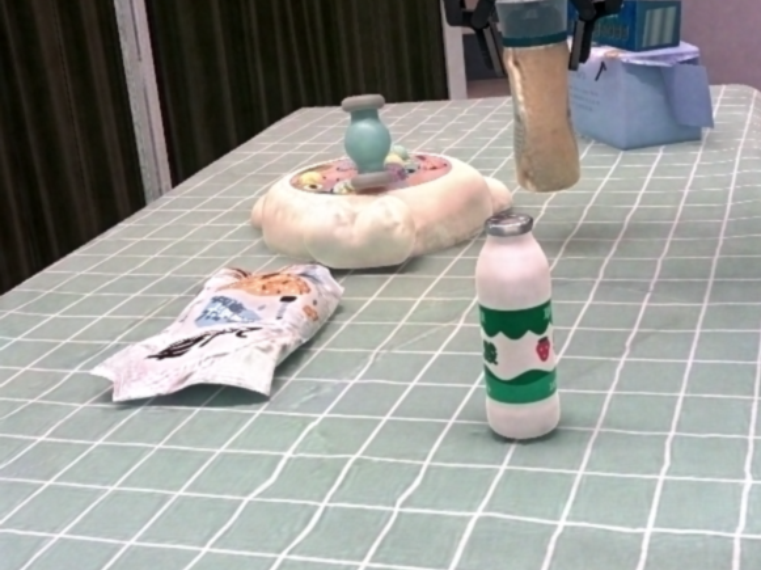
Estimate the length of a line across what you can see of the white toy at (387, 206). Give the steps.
True span: about 21.2 cm
Edges: (263, 235), (500, 181)
Span in pixels = sqrt((500 - 263)^2 + (235 - 181)^2) = 243 px
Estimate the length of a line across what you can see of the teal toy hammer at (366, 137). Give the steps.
True span: about 7.2 cm
Edges: (362, 95), (372, 187)
Span in pixels = sqrt((372 - 362)^2 + (187 - 95)^2) = 93 px
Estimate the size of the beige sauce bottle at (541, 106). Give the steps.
True span: about 10.9 cm
Edges: (535, 47), (550, 193)
Span in pixels = sqrt((550 - 535)^2 + (193 - 47)^2) = 147 px
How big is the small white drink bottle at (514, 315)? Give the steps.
True span: about 11.5 cm
Edges: (508, 212), (523, 438)
Span in pixels = sqrt((523 - 508)^2 + (438 - 212)^2) = 226 px
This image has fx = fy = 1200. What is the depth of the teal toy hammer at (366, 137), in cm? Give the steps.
Depth = focal length * true span / span in pixels = 1200 * 7.2 / 93 = 92.9 cm
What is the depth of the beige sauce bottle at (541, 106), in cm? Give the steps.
Depth = focal length * true span / span in pixels = 1200 * 10.9 / 147 = 89.0 cm
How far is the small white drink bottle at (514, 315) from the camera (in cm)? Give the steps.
Depth = focal length * true span / span in pixels = 1200 * 11.5 / 226 = 61.1 cm
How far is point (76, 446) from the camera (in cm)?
66.0
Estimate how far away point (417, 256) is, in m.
0.939
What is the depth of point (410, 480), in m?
0.584
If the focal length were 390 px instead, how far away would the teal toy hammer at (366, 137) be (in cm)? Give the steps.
Depth = focal length * true span / span in pixels = 390 * 7.2 / 93 = 30.2 cm
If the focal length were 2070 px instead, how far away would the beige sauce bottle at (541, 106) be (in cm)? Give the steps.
Depth = focal length * true span / span in pixels = 2070 * 10.9 / 147 = 153.5 cm
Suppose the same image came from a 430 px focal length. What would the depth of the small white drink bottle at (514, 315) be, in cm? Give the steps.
Depth = focal length * true span / span in pixels = 430 * 11.5 / 226 = 21.9 cm
